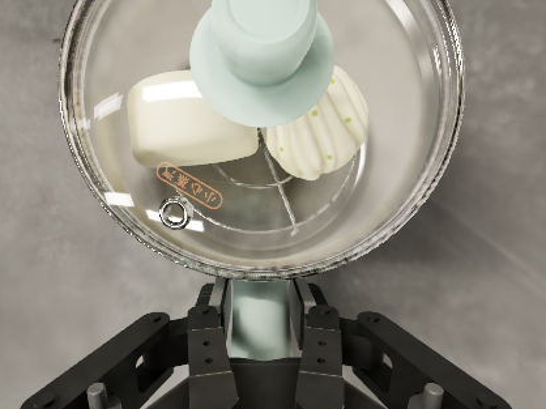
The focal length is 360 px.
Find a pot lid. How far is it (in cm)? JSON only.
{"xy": [213, 150], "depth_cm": 12.5}
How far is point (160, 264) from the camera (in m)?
0.232
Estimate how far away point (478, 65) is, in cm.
23.6
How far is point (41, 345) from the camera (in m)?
0.231
